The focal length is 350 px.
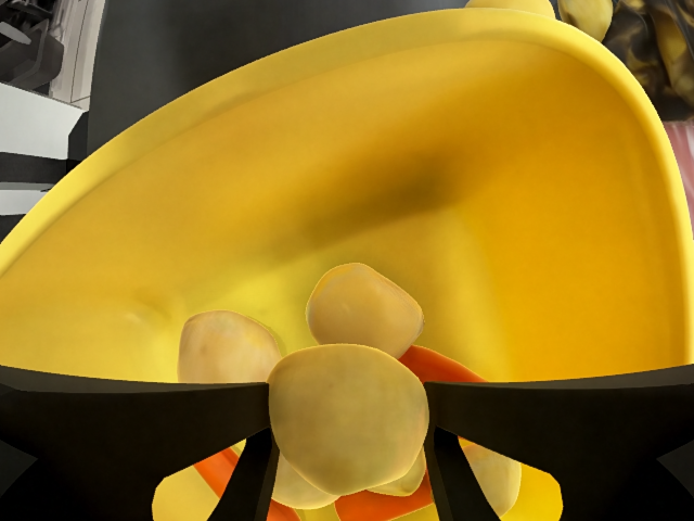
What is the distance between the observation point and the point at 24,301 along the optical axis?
73 millimetres

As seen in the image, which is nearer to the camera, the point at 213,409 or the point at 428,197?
the point at 213,409

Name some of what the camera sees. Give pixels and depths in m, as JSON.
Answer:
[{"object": "yellow potato", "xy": [328, 404], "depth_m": 0.063}]

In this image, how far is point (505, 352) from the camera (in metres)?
0.151

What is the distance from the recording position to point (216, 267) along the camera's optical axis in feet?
0.454

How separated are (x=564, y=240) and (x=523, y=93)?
0.050 meters

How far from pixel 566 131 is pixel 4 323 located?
16.8 cm

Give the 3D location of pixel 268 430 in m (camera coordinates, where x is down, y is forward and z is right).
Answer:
(0.038, 0.070, -0.017)

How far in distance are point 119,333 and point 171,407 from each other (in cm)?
13.5

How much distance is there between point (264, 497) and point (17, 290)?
0.084m

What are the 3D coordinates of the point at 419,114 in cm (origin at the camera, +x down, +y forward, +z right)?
(-3.9, 8.6, 1.9)

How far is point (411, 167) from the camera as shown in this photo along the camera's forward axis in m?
0.123

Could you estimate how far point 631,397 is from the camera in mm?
20

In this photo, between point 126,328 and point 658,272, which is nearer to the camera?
point 658,272

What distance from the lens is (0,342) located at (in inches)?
2.72

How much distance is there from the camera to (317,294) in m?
0.135

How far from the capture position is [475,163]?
11.4 centimetres

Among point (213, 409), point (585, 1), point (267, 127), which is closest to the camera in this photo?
point (213, 409)
